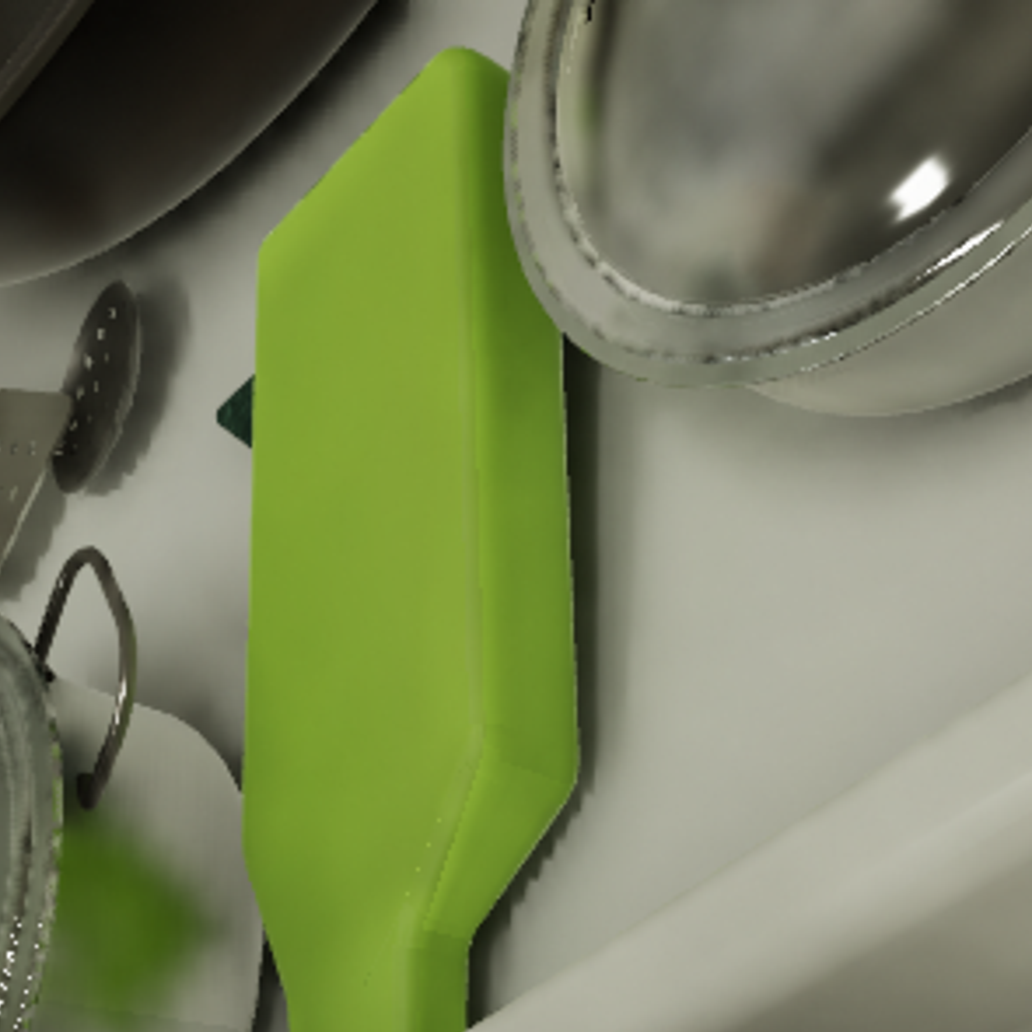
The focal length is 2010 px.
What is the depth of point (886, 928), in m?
0.160
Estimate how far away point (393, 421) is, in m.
0.245
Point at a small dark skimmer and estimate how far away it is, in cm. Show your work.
Position in the image: (120, 348)
Opposite edges: (68, 492), (128, 284)
Apparent size = √((128 − 68)² + (492 − 284)²) = 216 px
Real size ≈ 3.9 cm
Distance from the camera = focal length × real size / apparent size = 2010 × 3.9 / 216 = 36.3 cm
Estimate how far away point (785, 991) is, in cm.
16.6
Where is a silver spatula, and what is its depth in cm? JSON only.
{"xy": [47, 421], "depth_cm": 36.4}
